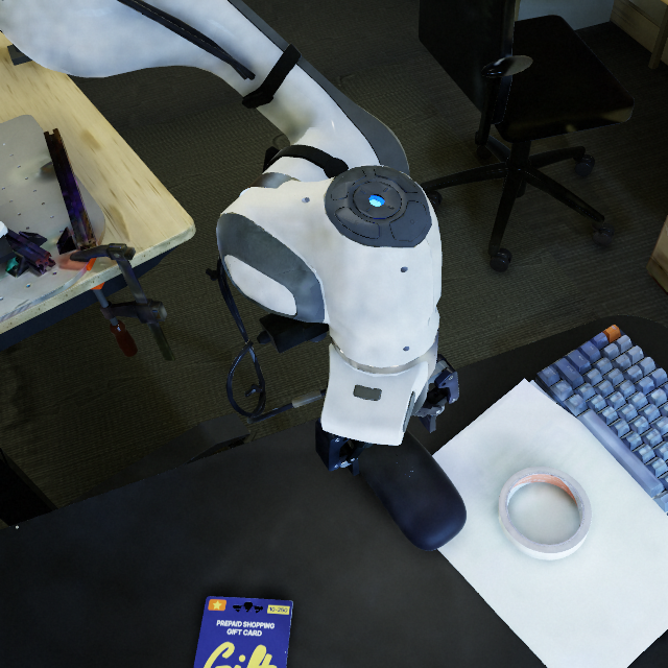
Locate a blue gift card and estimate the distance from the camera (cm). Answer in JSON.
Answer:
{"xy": [215, 644], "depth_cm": 68.4}

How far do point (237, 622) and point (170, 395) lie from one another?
1133 millimetres

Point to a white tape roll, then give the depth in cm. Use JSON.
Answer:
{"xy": [553, 550], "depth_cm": 69.2}

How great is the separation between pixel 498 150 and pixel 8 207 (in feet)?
4.80

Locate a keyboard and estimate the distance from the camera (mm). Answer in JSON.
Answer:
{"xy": [637, 409], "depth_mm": 779}

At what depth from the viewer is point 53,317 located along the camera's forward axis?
3.476ft

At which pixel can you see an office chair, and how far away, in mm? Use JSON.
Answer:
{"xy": [525, 72], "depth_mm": 1735}

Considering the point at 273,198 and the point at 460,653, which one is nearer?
the point at 273,198

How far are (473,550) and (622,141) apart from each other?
1956mm

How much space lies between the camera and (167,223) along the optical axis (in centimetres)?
105.3

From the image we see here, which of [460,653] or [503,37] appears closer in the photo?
[460,653]

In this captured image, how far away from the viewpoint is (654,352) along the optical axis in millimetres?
869

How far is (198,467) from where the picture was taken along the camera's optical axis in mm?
815

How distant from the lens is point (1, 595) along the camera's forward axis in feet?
2.42

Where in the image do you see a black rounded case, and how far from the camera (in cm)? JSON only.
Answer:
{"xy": [423, 503], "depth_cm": 71.4}

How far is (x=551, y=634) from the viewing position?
0.67 m

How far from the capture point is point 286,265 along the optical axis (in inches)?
18.78

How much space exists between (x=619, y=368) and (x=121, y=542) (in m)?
0.61

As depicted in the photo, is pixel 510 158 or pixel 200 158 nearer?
pixel 510 158

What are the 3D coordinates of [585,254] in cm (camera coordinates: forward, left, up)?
(197.1, -72.6, 23.1)

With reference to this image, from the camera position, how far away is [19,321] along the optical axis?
967 millimetres

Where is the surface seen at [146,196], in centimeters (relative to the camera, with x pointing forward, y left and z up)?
(109.7, 30.1, 22.1)
